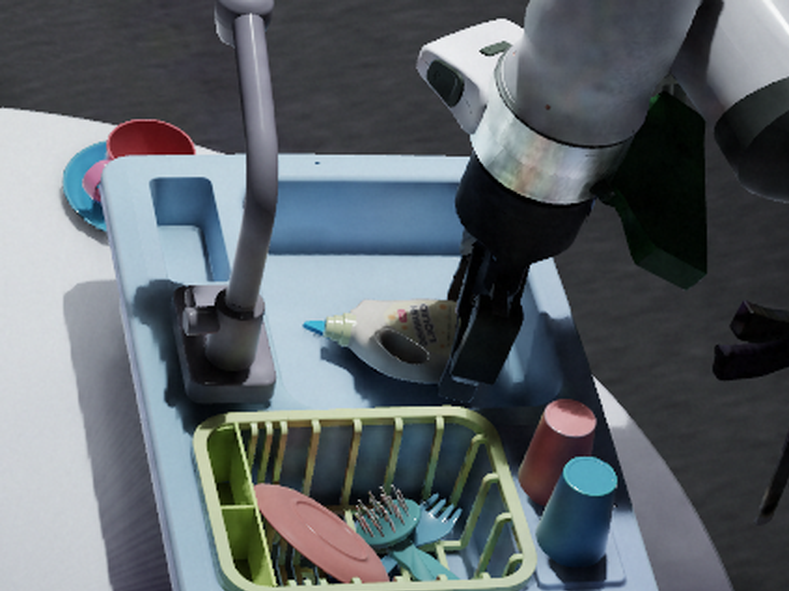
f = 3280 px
What is the real-world size of the turquoise cup located at [592, 493] at its longest (cm)?
6 centimeters
For a two-finger grasp, how wide is the turquoise cup located at [592, 493] (cm)?
4 centimeters
I want to know how far the grey faucet located at [228, 336] is from the camera. I need it in cm.
186 centimeters
